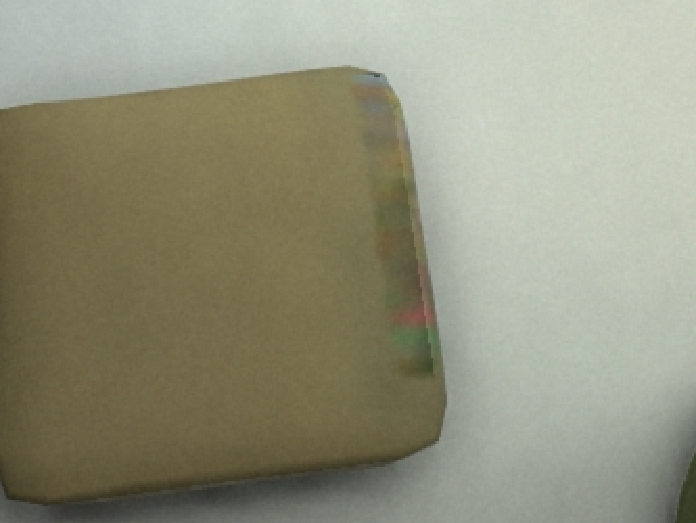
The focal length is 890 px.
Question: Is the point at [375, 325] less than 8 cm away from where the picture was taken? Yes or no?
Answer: no

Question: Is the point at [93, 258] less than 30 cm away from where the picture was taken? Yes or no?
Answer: yes

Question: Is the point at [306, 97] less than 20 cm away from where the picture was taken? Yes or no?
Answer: yes

